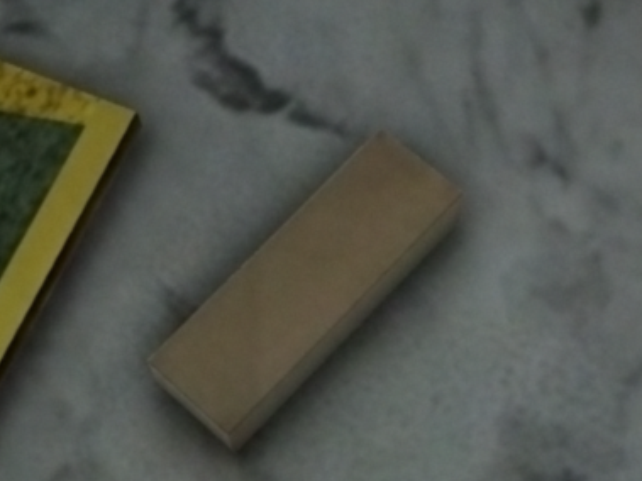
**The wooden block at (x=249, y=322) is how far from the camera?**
0.301 m from the camera.

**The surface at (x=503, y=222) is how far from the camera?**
0.324 m from the camera.

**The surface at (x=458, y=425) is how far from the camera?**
0.305 m from the camera.

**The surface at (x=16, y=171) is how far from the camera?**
0.326 m from the camera.

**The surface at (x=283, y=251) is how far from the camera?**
0.307 m from the camera.

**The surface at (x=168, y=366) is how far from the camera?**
0.297 m from the camera.

